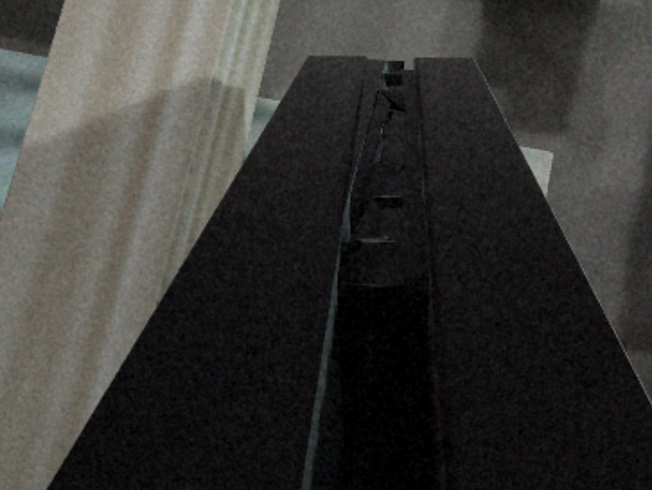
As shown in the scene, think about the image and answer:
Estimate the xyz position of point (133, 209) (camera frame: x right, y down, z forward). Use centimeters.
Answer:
(-2.4, -0.4, 9.3)

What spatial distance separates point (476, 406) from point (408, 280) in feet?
0.04

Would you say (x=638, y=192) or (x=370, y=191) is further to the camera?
(x=638, y=192)

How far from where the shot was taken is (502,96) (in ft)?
0.45

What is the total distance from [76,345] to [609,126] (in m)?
0.10

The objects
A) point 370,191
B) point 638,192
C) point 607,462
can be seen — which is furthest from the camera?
point 638,192

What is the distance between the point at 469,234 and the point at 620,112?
111 mm

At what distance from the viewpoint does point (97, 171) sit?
0.09 m

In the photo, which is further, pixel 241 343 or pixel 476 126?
pixel 476 126

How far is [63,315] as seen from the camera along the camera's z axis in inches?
3.55

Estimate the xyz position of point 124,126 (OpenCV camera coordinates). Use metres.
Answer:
(-0.025, -0.015, 0.096)

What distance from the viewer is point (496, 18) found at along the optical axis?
0.14 meters

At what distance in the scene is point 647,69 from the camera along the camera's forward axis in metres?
0.14

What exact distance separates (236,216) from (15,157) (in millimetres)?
90

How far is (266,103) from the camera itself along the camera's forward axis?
0.12 meters

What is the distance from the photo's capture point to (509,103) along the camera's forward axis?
138mm

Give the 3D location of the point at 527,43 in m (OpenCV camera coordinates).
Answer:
(0.040, -0.040, 0.141)

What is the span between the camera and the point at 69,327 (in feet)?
0.29

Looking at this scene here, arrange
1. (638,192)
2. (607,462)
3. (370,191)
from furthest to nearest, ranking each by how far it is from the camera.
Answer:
(638,192) → (370,191) → (607,462)

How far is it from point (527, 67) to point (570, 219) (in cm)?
3.2

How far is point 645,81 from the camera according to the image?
13.7 cm

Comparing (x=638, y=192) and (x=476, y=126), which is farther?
(x=638, y=192)
